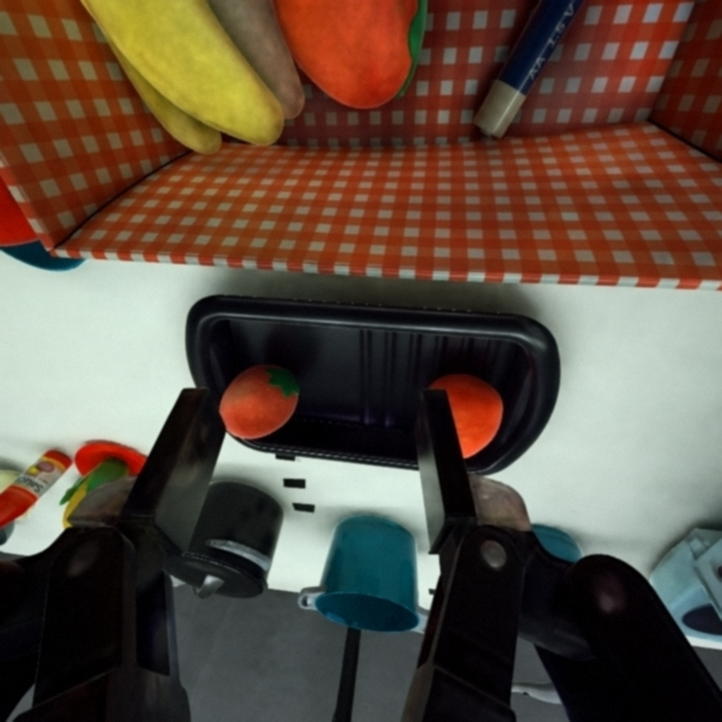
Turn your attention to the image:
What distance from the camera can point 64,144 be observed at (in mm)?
124

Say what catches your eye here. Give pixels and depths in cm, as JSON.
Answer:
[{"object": "red sauce bottle", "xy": [44, 474], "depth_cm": 40.0}, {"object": "teal pot", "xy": [381, 590], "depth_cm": 34.2}, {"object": "plush fruit", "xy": [240, 408], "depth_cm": 22.2}, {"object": "black cookware", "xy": [186, 572], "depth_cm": 34.8}, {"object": "battery", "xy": [525, 74], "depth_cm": 13.5}]

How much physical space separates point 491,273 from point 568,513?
0.342 metres

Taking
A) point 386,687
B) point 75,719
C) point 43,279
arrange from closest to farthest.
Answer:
point 75,719 < point 43,279 < point 386,687

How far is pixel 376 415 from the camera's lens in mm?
296

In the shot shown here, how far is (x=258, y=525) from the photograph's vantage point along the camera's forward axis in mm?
374

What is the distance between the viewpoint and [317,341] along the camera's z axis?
0.259 metres

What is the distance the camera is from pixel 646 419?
0.260 meters

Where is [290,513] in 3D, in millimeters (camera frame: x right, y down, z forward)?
(-87, 190, 432)

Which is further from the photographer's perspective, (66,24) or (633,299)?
(633,299)

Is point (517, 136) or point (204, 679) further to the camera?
point (204, 679)

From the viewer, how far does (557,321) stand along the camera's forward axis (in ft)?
0.729

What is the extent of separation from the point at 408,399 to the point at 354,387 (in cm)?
4.4

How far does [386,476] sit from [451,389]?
0.164 m

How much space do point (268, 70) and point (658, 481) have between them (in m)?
0.394

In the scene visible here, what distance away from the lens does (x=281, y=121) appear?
0.125 metres

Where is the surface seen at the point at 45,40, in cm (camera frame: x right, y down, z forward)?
(-10.2, -10.4, 11.3)

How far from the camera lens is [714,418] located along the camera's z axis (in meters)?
0.250
